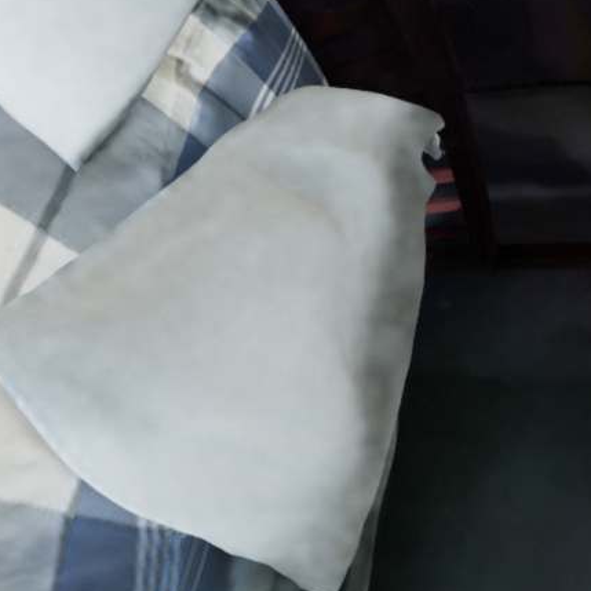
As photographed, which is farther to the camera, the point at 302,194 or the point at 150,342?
the point at 302,194

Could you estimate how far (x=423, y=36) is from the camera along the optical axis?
0.497m

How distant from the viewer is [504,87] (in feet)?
4.502

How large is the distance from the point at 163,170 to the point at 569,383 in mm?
1001

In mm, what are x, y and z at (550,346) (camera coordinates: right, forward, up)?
(676, 871, -114)

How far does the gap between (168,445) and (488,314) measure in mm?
1045

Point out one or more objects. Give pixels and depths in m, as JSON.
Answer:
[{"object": "white pillow", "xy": [294, 369], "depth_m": 0.192}]

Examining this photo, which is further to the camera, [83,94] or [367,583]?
[367,583]

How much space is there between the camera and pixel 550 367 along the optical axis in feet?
2.781

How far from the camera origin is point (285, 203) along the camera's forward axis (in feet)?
0.701

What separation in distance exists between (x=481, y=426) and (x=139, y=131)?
3.144 feet

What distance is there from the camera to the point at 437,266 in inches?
41.51

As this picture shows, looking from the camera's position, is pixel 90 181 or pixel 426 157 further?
pixel 426 157

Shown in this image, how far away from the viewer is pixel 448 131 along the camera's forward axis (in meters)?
0.657

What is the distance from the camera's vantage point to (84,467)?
12.3 centimetres

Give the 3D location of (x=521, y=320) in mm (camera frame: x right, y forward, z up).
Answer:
(621, 945, -52)

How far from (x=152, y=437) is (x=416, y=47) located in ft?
2.120

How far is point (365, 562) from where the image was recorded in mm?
546
